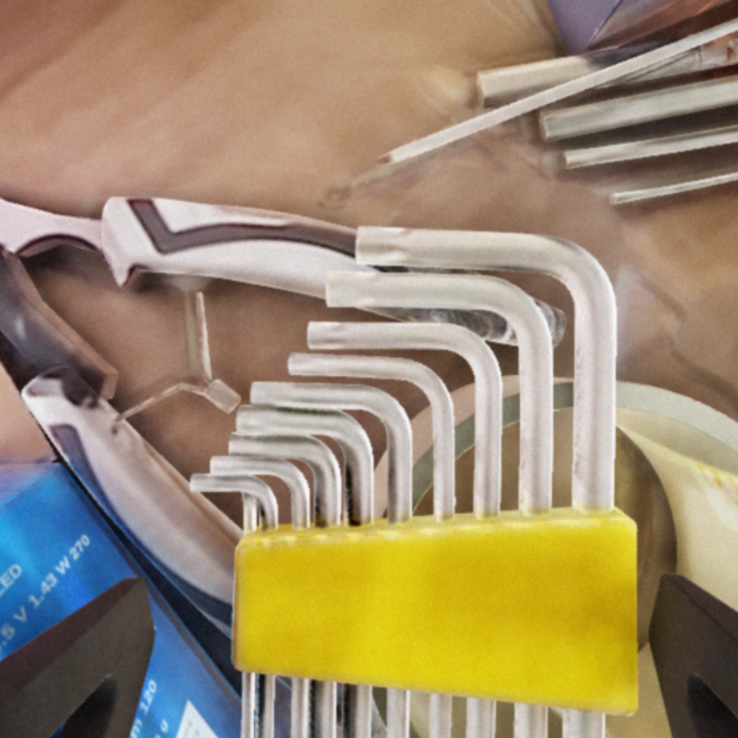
Operator: Who is nearer to the camera, the spot at 673,525 or the spot at 350,279? Use a full sentence.
Robot: Out of the spot at 673,525 and the spot at 350,279, closest to the camera is the spot at 350,279.
Operator: Work out how far the spot at 497,75 is from the camera's viewpoint. Use a full sentence.
Robot: The distance between the lens and the spot at 497,75 is 156 mm.
Operator: How far away does the spot at 325,60 sit from the point where this was shot? Use a full sentence.
Robot: Measured from the camera, the spot at 325,60 is 164 mm away.
Operator: Determine whether the spot at 19,396 is located at a distance greater than 200 mm from the camera.
Robot: no
Operator: Compute the depth of the spot at 209,315 in camera coordinates. Use a full sentence.
Robot: In this image, the depth of the spot at 209,315 is roughly 166 mm.
